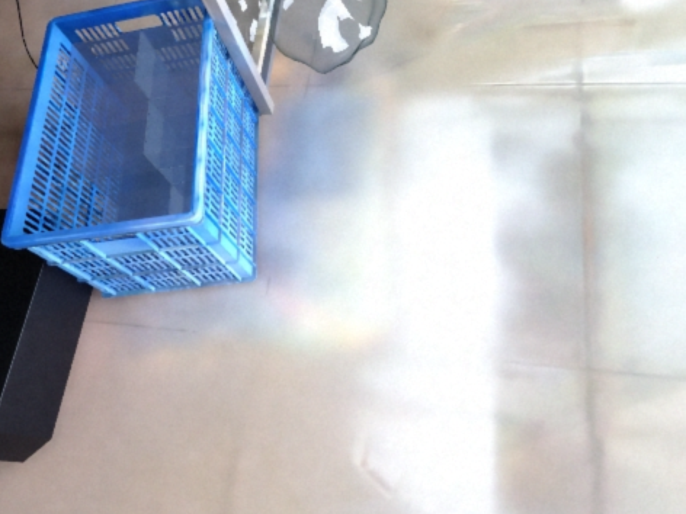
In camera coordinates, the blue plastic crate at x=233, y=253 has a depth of 1.41 m.
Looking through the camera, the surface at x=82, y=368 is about 1.53 m away.
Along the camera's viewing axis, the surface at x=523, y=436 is 1.28 m out.
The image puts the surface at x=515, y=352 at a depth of 1.35 m.
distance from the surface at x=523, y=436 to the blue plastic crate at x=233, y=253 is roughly 0.79 m
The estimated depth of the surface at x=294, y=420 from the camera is 1.38 m.
